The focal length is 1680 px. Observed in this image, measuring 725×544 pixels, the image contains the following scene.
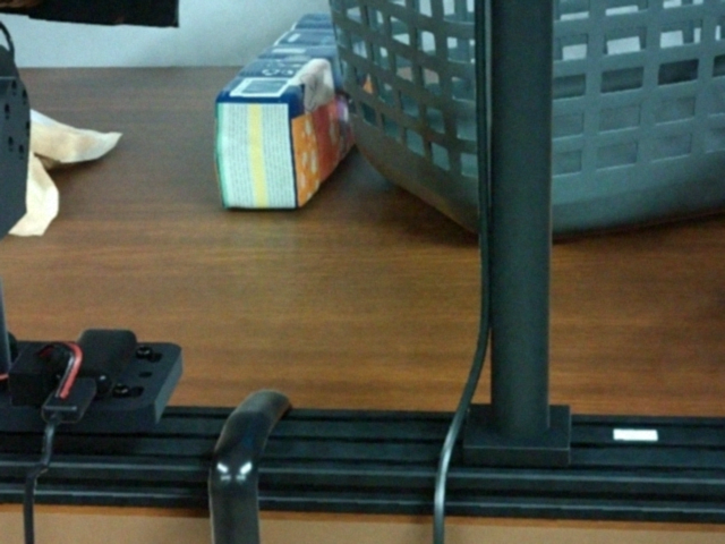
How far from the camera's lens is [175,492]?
0.686 meters

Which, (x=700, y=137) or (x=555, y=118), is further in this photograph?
(x=555, y=118)

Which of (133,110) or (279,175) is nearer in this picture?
(279,175)

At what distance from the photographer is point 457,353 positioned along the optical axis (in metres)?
0.828

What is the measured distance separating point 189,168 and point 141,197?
0.070m

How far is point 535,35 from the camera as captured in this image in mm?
610

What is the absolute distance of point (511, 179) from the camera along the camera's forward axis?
0.631 meters

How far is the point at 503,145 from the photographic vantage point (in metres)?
0.628

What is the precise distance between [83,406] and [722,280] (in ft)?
1.321

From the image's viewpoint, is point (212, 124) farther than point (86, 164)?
Yes

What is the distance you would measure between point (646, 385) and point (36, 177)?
1.500 feet

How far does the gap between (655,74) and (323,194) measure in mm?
248

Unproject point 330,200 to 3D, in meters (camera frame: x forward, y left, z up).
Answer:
(1.073, 0.021, 0.046)

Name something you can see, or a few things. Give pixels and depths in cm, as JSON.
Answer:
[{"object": "black cable", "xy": [482, 207], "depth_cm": 64.1}]

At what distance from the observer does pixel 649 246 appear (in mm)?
967

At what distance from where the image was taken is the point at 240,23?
143.1 centimetres

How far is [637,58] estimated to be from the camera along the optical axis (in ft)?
3.038

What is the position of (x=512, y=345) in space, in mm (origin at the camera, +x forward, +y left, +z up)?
(656, -58, -28)
